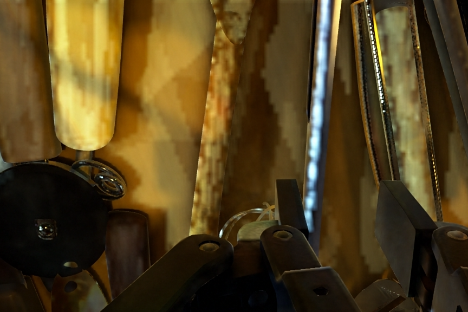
Query: How much farther forward along the gripper's pointing direction is the cream handled utensil near (73, 23) than the fingertips? Use inches. Return JSON.
Result: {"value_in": 2.4}
Query: Gripper aimed at the surface at (354, 130), within 2 inches? Return JSON.
Result: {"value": true}
Query: Give the lateral move that would center the gripper on the cream handled utensil near (73, 23). Use inches. Return JSON. Count right as positive.
Result: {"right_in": -4.1}
Query: From the wrist camera view, how far is the surface at (94, 310) from the fingertips? Use inches. Return JSON.
Result: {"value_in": 6.6}
Query: Is the surface at (148, 249) left or right of the robot hand? Return JSON.
Result: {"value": "left"}
